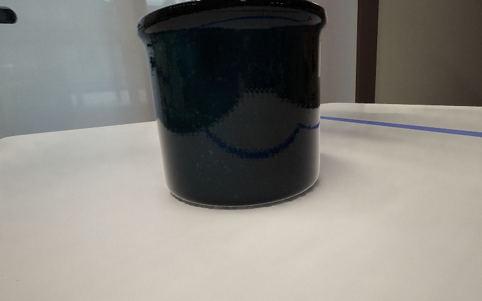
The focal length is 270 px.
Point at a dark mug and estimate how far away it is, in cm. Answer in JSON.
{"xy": [267, 123], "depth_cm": 12.1}
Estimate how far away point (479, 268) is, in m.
0.081
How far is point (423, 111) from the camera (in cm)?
44.4
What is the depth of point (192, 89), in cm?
12.0
